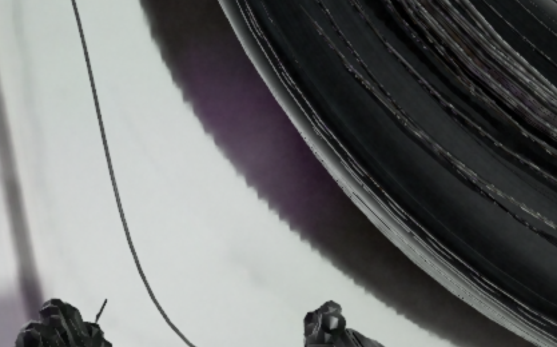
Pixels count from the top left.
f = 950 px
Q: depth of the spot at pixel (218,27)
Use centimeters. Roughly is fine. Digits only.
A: 28
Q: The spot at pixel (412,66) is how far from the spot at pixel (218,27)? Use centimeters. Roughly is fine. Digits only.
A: 9
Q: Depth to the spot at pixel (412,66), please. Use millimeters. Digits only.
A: 205
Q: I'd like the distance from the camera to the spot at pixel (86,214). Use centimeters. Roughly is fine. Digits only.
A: 28
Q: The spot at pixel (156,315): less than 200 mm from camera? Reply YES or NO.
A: NO
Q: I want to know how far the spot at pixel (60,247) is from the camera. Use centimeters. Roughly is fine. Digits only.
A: 28
